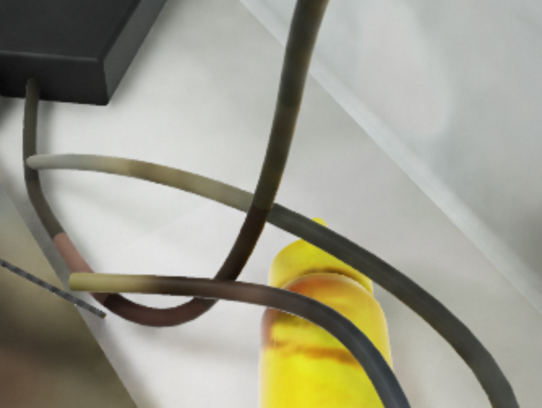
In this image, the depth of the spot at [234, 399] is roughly 23.9 centimetres.
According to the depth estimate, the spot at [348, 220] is 29.8 centimetres from the camera.
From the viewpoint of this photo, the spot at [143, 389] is 24.1 centimetres away.
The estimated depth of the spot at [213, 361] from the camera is 24.9 centimetres.
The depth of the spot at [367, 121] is 34.3 centimetres.
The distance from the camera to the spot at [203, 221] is 29.7 centimetres.
